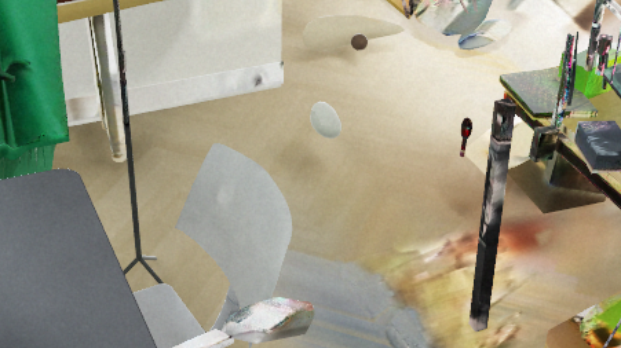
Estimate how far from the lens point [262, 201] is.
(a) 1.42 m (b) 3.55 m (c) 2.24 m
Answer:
c
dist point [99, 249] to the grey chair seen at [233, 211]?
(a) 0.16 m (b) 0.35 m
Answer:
b
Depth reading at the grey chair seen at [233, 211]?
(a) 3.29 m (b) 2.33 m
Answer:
b
